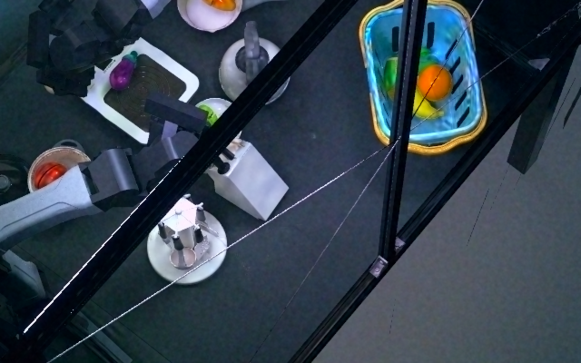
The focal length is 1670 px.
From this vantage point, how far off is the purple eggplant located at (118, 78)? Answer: 291 cm
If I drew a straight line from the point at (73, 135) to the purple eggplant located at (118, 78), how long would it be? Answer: 13 cm
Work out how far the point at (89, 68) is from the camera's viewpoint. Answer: 284 cm
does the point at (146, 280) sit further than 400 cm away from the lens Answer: no
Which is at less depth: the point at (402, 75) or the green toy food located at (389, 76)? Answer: the point at (402, 75)
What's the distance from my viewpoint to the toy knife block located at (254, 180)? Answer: 282 cm
